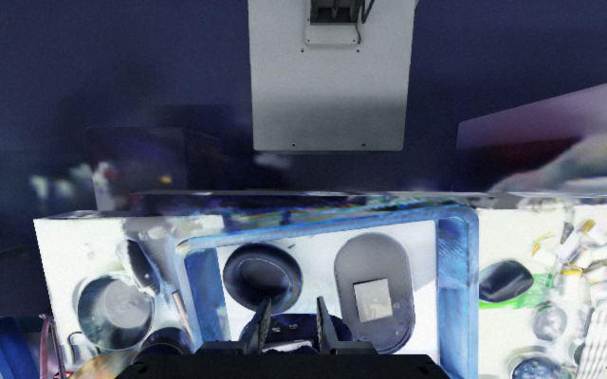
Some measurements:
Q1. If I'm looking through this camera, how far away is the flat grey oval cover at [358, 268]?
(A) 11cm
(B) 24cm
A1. B

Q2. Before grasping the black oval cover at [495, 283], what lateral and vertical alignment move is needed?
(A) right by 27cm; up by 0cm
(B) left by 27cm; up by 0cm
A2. A

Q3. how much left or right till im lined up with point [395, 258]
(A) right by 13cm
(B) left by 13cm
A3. A

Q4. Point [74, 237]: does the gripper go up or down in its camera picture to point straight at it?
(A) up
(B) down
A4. A

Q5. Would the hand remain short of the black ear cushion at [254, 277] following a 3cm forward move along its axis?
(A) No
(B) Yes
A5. B

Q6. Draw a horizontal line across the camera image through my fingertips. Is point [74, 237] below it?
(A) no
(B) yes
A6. A

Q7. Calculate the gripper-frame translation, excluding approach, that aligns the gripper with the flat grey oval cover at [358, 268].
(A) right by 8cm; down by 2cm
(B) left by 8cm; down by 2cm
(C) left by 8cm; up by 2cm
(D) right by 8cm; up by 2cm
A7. D

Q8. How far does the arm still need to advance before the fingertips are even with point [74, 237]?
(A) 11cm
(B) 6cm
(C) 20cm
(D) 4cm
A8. B

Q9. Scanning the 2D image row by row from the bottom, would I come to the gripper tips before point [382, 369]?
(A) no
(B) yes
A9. A

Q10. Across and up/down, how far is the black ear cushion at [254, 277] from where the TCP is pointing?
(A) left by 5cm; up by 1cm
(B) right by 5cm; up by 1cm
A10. A

